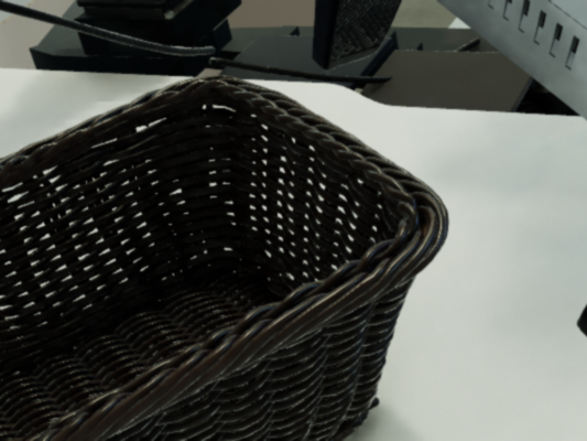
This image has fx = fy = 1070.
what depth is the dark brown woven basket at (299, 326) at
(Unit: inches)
Somewhere near 14 inches.
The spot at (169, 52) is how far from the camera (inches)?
Depth: 27 inches.
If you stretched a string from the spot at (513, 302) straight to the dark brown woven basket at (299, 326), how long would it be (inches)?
Around 7 inches, point to point.
